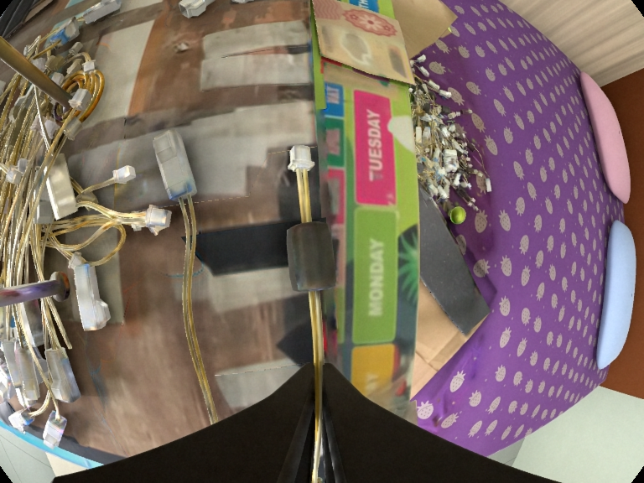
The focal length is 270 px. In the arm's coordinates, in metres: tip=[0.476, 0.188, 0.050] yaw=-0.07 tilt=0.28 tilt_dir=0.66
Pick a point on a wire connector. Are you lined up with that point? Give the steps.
Wire connector: at (178, 179)
Going straight down, the gripper lands at: (307, 355)
Gap right in the picture ≈ -0.048 m
Gap up in the picture ≈ 0.067 m
Picture right, in the arm's axes = (cos(yaw), sin(yaw)) = (cos(-0.07), sin(-0.07)) = (0.998, -0.070)
Picture up, in the arm's axes = (-sin(yaw), cos(yaw)) = (0.070, 0.998)
Move = gap right · picture right + gap up · picture up = -0.048 · (0.998, -0.070) + 0.067 · (0.070, 0.998) = (-0.043, 0.070) m
Goal = tip + move = (0.476, 0.188) + (-0.043, 0.070) = (0.433, 0.258) m
Distance to move = √((-0.043)² + 0.070²) = 0.082 m
Lined up (within 0.02 m)? 0.082 ≥ 0.02, so no
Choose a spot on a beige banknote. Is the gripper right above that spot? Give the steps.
Beige banknote: at (362, 34)
Going straight down, the gripper lands at: (307, 355)
Gap right in the picture ≈ 0.038 m
Gap up in the picture ≈ 0.181 m
Picture right, in the arm's axes = (cos(yaw), sin(yaw)) = (cos(-0.07), sin(-0.07)) = (0.998, -0.070)
Picture up, in the arm's axes = (-sin(yaw), cos(yaw)) = (0.070, 0.998)
Move = gap right · picture right + gap up · picture up = 0.038 · (0.998, -0.070) + 0.181 · (0.070, 0.998) = (0.051, 0.178) m
Goal = tip + move = (0.476, 0.188) + (0.051, 0.178) = (0.527, 0.366) m
Distance to move = √(0.051² + 0.178²) = 0.185 m
Lined up (within 0.02 m)? 0.185 ≥ 0.02, so no
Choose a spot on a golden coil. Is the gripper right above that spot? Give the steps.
Golden coil: at (78, 77)
Going straight down, the gripper lands at: (307, 355)
Gap right in the picture ≈ -0.122 m
Gap up in the picture ≈ 0.128 m
Picture right, in the arm's axes = (cos(yaw), sin(yaw)) = (cos(-0.07), sin(-0.07)) = (0.998, -0.070)
Picture up, in the arm's axes = (-sin(yaw), cos(yaw)) = (0.070, 0.998)
Move = gap right · picture right + gap up · picture up = -0.122 · (0.998, -0.070) + 0.128 · (0.070, 0.998) = (-0.113, 0.136) m
Goal = tip + move = (0.476, 0.188) + (-0.113, 0.136) = (0.363, 0.324) m
Distance to move = √((-0.113)² + 0.136²) = 0.177 m
Lined up (within 0.02 m)? 0.177 ≥ 0.02, so no
